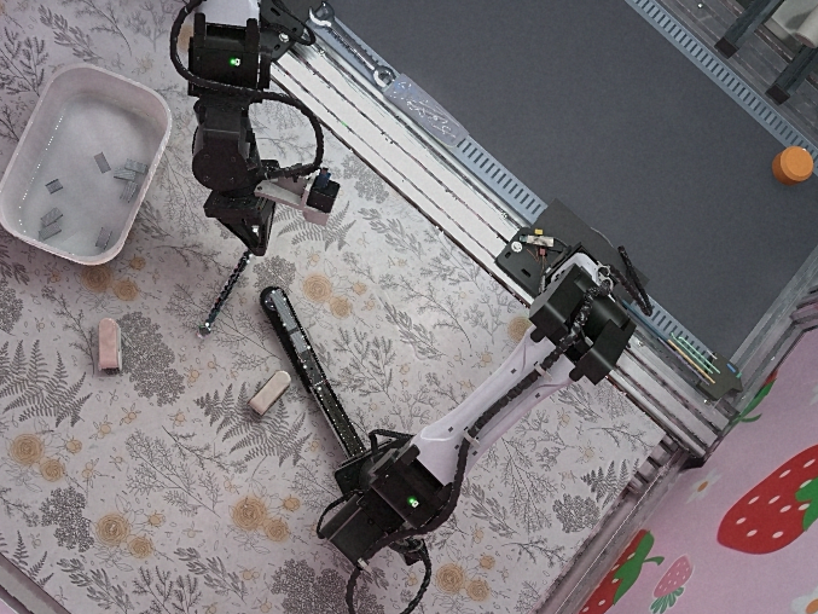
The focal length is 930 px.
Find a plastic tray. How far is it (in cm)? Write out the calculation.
Position in the image: (115, 102)
Endpoints: (45, 250), (122, 76)
Size in the image = √((122 - 45)² + (250 - 76)²) = 190 px
Real size ≈ 24.6 cm
Distance from the camera = focal length · real size / size in the image = 930 · 24.6 / 190 = 120.4 cm
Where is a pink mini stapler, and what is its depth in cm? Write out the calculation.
Position in the image: (106, 348)
Endpoints: (109, 318), (109, 367)
Size in the image = 367 - 318 = 49 px
Real size ≈ 6.2 cm
Distance from the camera = focal length · real size / size in the image = 930 · 6.2 / 49 = 117.7 cm
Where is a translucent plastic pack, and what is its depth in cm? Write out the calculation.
Position in the image: (411, 96)
Endpoints: (392, 83), (461, 140)
Size in the image = √((461 - 392)² + (140 - 83)²) = 89 px
Real size ≈ 12.6 cm
Distance from the camera = focal length · real size / size in the image = 930 · 12.6 / 89 = 131.7 cm
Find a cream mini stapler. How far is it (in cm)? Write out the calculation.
Position in the image: (266, 397)
Endpoints: (255, 409), (287, 373)
Size in the image = √((287 - 255)² + (409 - 373)²) = 48 px
Real size ≈ 6.3 cm
Distance from the camera = focal length · real size / size in the image = 930 · 6.3 / 48 = 122.1 cm
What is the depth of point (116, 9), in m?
1.278
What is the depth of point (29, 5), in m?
1.259
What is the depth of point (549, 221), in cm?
133.1
